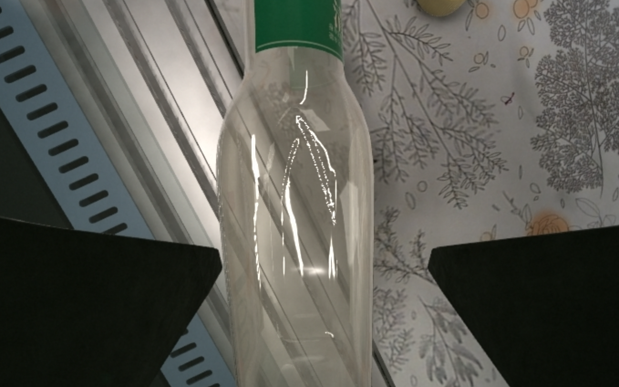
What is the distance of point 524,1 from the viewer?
116 millimetres

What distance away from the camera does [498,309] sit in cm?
5.7

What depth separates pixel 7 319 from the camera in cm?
3.5

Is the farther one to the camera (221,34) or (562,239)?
(221,34)

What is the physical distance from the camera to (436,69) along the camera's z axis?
0.121m

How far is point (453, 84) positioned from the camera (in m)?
0.122

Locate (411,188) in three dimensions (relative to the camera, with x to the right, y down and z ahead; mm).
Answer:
(65, -4, 129)

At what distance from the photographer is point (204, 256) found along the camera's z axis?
3.35 inches

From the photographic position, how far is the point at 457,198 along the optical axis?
5.11 inches

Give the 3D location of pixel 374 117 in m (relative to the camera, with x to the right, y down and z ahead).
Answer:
(0.040, -0.046, 0.124)

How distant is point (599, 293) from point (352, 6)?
0.497 ft

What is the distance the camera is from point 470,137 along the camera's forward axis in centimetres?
12.5

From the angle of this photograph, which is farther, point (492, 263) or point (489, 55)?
point (489, 55)

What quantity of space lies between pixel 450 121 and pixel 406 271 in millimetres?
98

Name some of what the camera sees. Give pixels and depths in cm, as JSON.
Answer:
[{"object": "clear bottle", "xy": [304, 95], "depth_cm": 6.5}]

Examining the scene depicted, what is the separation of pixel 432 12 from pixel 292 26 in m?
0.100

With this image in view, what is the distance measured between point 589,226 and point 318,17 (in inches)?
8.35

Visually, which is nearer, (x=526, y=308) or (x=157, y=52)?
(x=526, y=308)
